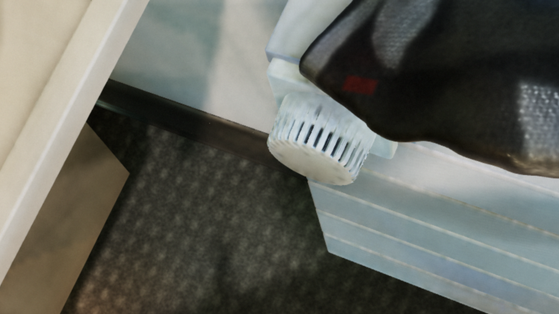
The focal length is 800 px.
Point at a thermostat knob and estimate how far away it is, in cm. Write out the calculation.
Position in the image: (330, 155)
Edge pixels: (276, 117), (365, 159)
Apparent size = sqrt((365 - 276)**2 + (159 - 117)**2) = 98 px
Physical size ~ 6.0 cm
Depth = focal length * physical size / apparent size = 800 * 6.0 / 98 = 49.0 cm
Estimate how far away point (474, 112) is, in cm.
40.8
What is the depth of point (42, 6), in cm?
41.5
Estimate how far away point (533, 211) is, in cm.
53.7
